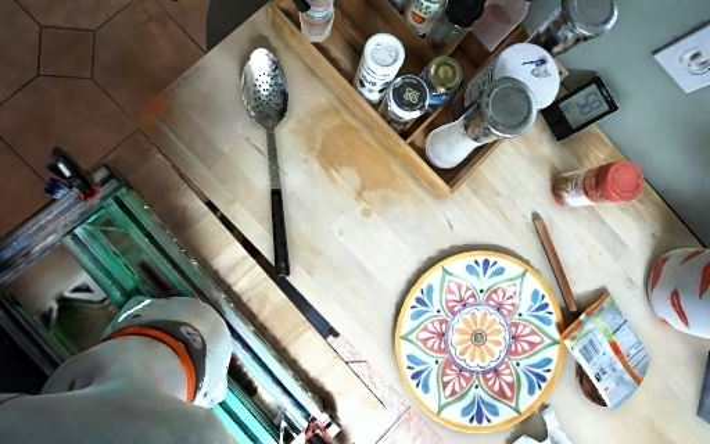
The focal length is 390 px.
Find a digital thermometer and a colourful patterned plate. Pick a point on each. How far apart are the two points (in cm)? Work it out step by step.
Digital thermometer: pixel (560, 117), depth: about 60.2 cm
Colourful patterned plate: pixel (508, 365), depth: about 59.3 cm
Gap across the image: about 39.1 cm
Depth gap = 60.2 - 59.3 = 0.9 cm
Total distance = sqrt(gap across the image^2 + depth gap^2) = sqrt(39.1^2 + 0.9^2) = 39.1 cm
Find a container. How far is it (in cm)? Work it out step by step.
Pixel: (319, 14)
Edge pixels: (299, 20), (332, 20)
Size in the image = 332 - 299 = 33 px
Actual size: about 4.3 cm
Depth = focal length * actual size / size in the image = 390 * 4.3 / 33 = 50.8 cm
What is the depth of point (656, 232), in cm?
64.5
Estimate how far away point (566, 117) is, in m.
0.599
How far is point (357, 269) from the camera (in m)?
0.575
